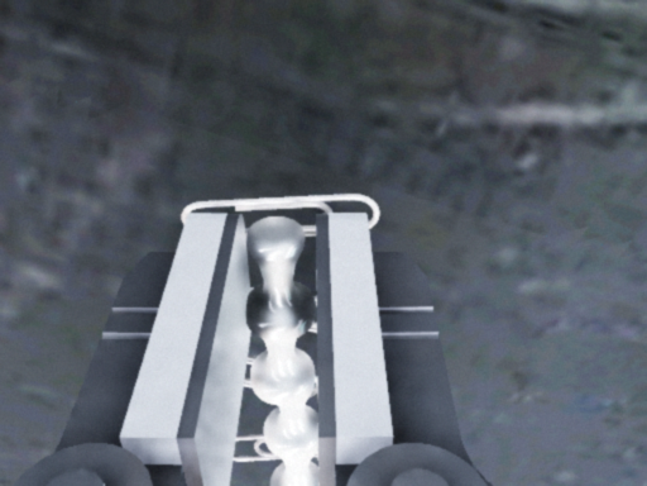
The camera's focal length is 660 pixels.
**Determine whether the paperclip at [295, 203] is located at a distance greater than 4 cm from the camera.
1. No
2. Yes**
2

**Find the distance between point [278, 261] and the camera.
1. 8.4 cm
2. 5.0 cm**
1

**From where the camera sits, does point [36, 198] lie nearer than point [598, 382]?
1. Yes
2. No**
1

**am i right that point [42, 276] is further from camera than point [406, 93]
1. Yes
2. No**
1

**Which is further into the scene, point [12, 337] or point [388, 158]?
1. point [12, 337]
2. point [388, 158]**
1

**Point [388, 158] to the paperclip at [295, 203], how far?
1. 1.3 cm
2. 2.0 cm
3. 4.6 cm
4. 3.0 cm**
3

